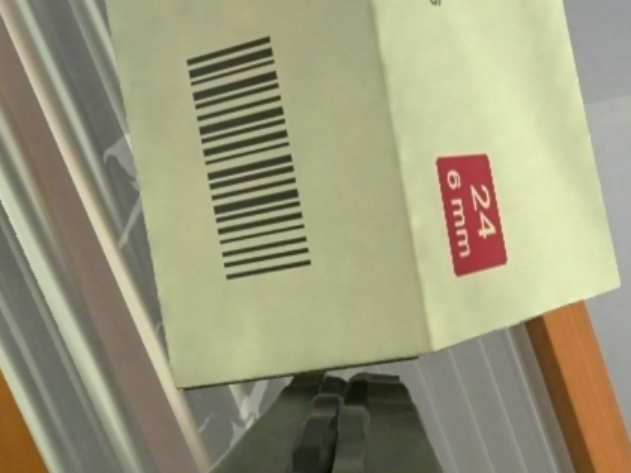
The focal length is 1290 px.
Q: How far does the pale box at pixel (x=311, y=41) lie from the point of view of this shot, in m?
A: 0.131m, roughly.
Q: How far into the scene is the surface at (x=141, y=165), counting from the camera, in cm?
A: Roughly 14.5cm.
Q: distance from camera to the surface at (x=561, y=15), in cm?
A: That's 16.9cm.
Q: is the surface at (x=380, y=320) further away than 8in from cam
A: Nope.
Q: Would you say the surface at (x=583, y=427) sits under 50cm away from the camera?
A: Yep.
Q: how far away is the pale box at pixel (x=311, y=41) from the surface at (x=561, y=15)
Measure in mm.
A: About 52mm, straight-line.
